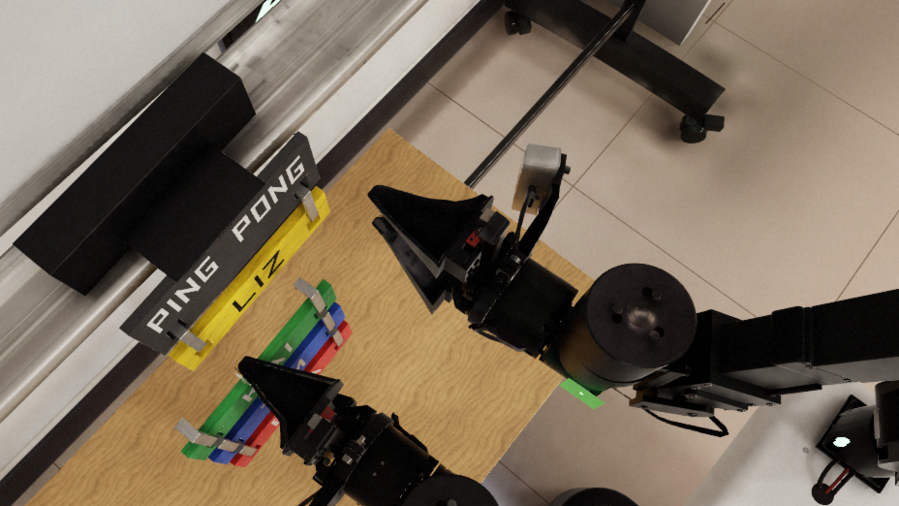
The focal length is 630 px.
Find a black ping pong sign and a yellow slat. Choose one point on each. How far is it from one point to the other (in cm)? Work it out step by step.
Black ping pong sign: pixel (215, 233), depth ≈ 37.8 cm
Yellow slat: pixel (246, 293), depth ≈ 46.2 cm
Difference across the image ≈ 3.5 cm
Depth difference = 46.2 − 37.8 = 8.4 cm
Distance = √(difference across the image² + depth difference²) = √(3.5² + 8.4²) = 9.1 cm
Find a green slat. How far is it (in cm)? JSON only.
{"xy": [224, 424], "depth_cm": 46.5}
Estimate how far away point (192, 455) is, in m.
0.447
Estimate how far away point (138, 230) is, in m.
0.380
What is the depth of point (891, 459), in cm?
45.9
